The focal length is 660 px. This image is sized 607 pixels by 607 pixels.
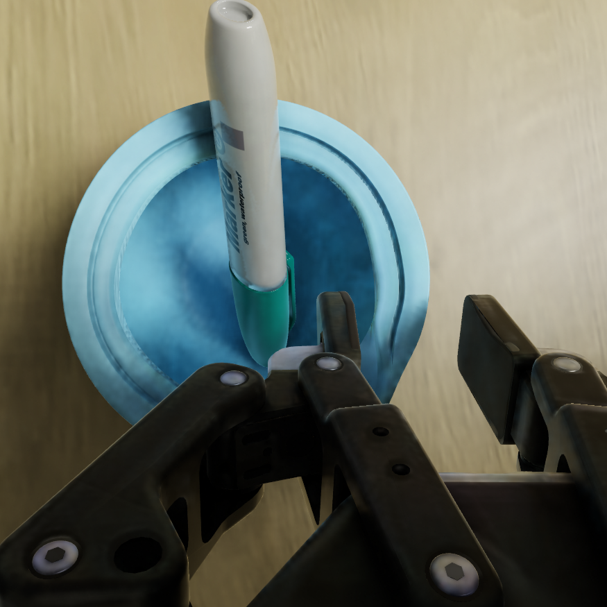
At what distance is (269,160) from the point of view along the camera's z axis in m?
0.164

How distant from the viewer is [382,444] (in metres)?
0.095

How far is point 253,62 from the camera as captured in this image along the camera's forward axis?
0.141 m

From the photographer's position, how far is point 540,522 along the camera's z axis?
9.1 cm

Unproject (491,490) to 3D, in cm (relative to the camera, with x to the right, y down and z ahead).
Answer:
(2.8, 2.7, 9.7)

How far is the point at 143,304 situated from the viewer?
0.237 m

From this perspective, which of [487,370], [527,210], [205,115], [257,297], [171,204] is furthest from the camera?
[527,210]

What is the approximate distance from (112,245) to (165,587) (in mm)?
123

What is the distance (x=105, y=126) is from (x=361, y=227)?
0.107 m

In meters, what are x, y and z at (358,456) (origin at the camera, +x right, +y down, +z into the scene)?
(0.008, 0.021, 0.093)

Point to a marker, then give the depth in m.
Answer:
(248, 166), 0.164 m

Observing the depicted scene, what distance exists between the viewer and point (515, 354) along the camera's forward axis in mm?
138

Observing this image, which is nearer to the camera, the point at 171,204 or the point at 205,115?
the point at 205,115

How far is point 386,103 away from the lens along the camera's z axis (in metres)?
0.255

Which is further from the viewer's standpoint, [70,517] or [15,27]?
[15,27]

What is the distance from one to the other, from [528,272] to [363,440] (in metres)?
0.186

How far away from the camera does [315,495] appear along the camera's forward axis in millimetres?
126

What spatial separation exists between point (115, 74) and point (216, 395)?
180mm
